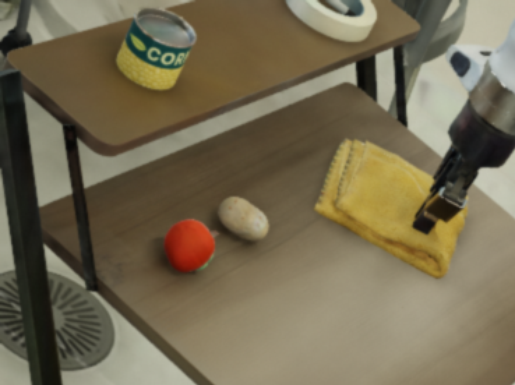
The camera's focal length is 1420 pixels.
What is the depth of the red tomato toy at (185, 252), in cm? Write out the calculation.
Actual size ≈ 5.3 cm
Edge pixels: (175, 269), (202, 224)
Size in the image = √((202 - 175)² + (269 - 224)²) = 52 px
Distance = focal length × actual size / size in the image = 1420 × 5.3 / 52 = 144.7 cm
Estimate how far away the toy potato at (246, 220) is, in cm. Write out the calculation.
Actual size ≈ 5.7 cm
Edge pixels: (221, 203), (265, 234)
Size in the image = √((265 - 221)² + (234 - 203)²) = 54 px
Distance = focal length × actual size / size in the image = 1420 × 5.7 / 54 = 149.9 cm
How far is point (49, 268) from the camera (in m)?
2.45
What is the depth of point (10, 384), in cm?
221.2
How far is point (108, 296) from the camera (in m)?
1.39
